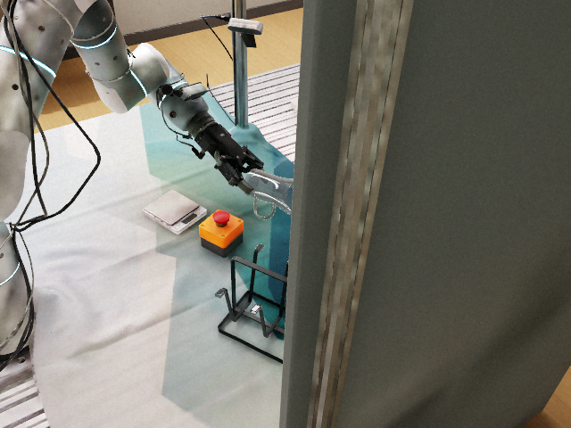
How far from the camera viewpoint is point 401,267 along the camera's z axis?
73.5 centimetres

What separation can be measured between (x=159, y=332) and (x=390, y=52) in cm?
88.5

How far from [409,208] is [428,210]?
1.67 inches

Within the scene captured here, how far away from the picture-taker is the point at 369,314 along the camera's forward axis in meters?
0.759

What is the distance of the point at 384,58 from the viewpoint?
43.6 cm

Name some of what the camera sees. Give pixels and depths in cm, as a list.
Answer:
- orange box (230, 230): 132.1 cm
- clear container (262, 182): 138.5 cm
- silver kitchen scale (177, 214): 142.3 cm
- black cup rack (234, 308): 121.3 cm

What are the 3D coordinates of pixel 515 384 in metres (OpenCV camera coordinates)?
(0.584, 0.434, 1.468)

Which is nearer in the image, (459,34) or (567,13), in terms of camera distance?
(459,34)

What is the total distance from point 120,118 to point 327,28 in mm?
1457

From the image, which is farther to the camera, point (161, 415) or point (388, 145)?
point (161, 415)

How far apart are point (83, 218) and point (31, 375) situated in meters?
0.446

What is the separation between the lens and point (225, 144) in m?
1.410

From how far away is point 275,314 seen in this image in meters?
1.223

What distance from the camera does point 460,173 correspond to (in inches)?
26.94

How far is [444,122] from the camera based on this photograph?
60.3 centimetres

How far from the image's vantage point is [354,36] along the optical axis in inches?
17.44

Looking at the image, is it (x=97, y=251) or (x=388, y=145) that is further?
(x=97, y=251)

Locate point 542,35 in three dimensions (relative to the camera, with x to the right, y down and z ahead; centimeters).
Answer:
(27.3, -19.0, 61.5)
